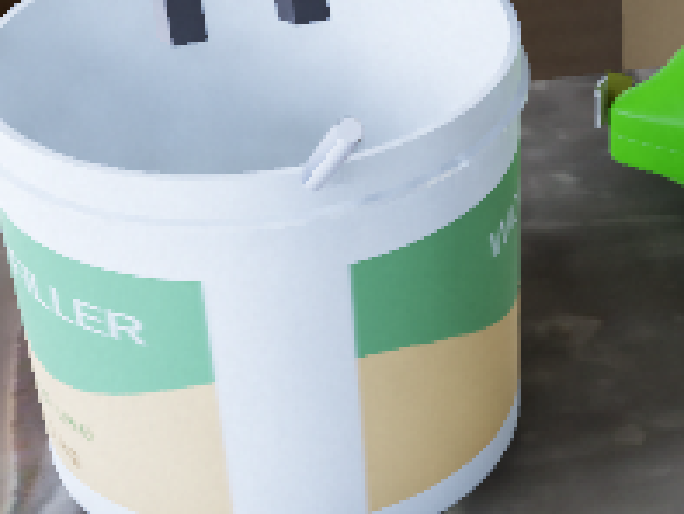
From this vantage point, how far off is pixel (453, 258)? 448 mm
What's the extra depth of pixel (626, 26) beyond pixel (376, 213)? 1381 mm
how far apart pixel (626, 26) and pixel (637, 64) 31 mm
